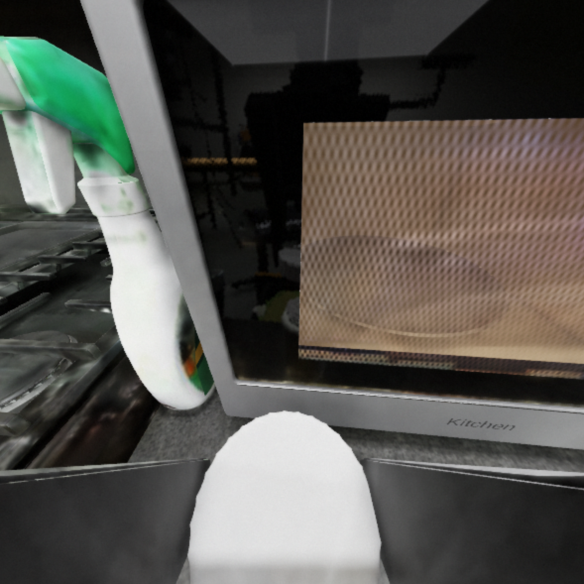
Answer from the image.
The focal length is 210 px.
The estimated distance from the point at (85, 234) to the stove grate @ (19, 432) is 0.42 meters.
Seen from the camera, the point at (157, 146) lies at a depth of 0.08 meters.
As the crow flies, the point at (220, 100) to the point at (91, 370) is 0.22 meters.
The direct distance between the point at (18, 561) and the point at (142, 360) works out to 0.18 meters.
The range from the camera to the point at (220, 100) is 0.08 meters.
